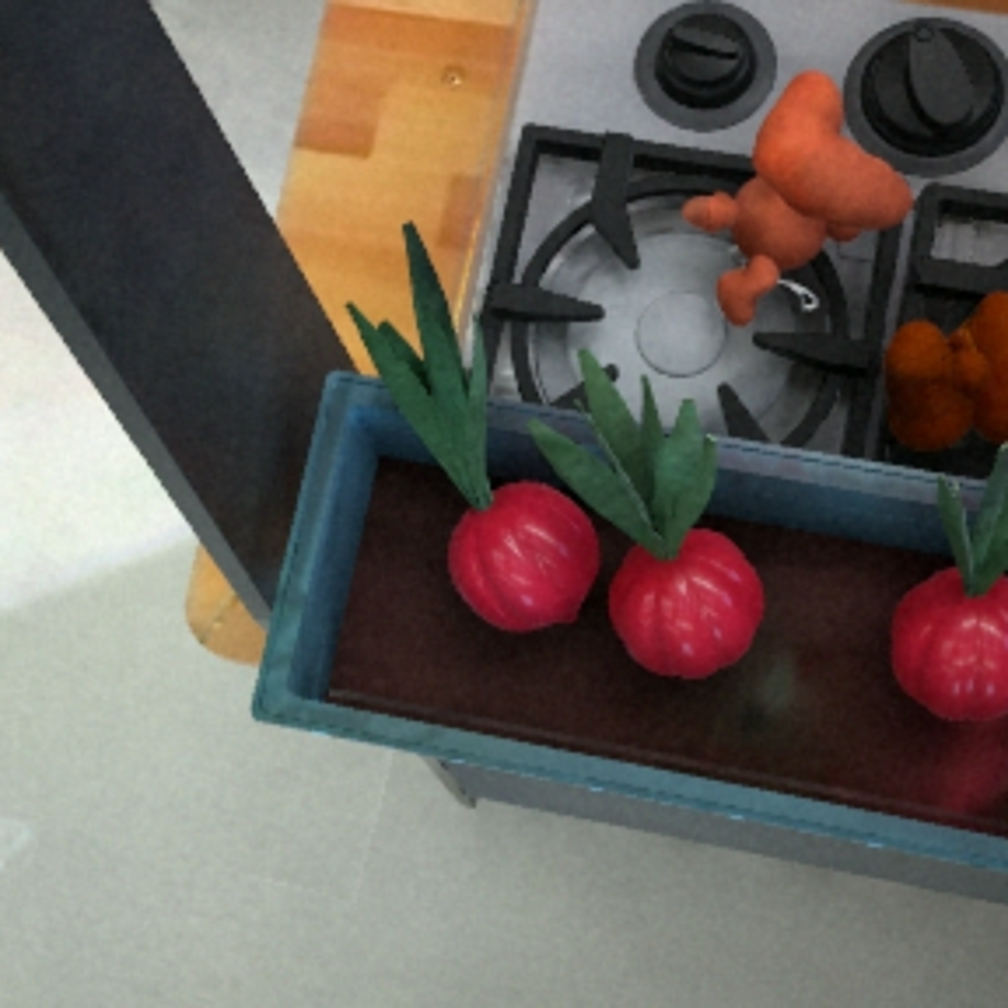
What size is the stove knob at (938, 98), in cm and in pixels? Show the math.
True size ≈ 4.8 cm
Opposite edges: (882, 42), (979, 139)
Apparent size = √((979 - 882)² + (139 - 42)²) = 137 px
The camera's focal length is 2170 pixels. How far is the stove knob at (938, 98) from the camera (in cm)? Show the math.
Distance from the camera = focal length · true size / apparent size = 2170 · 4.8 / 137 = 76.0 cm
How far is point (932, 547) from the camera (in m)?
0.61
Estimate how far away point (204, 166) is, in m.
0.49
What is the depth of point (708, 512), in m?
0.63
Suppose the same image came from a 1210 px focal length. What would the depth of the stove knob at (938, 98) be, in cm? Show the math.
Distance from the camera = focal length · true size / apparent size = 1210 · 4.8 / 137 = 42.4 cm
